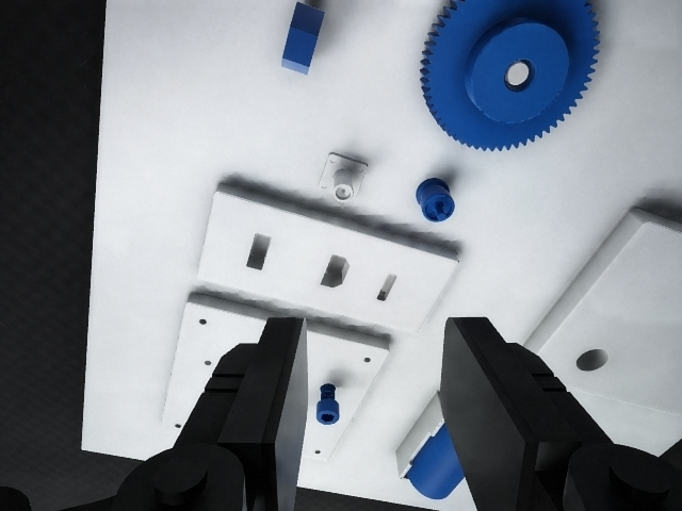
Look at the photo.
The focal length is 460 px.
distant one of the blue block located at 306,28, the small blue cylinder located at 329,416: the small blue cylinder
camera depth of the point at 597,115: 0.19m
which farther the point at 76,133 vs the point at 127,429: the point at 127,429
estimated depth of the point at 112,168: 0.19m
camera proximity the point at 288,398 vs the point at 57,430: the point at 288,398
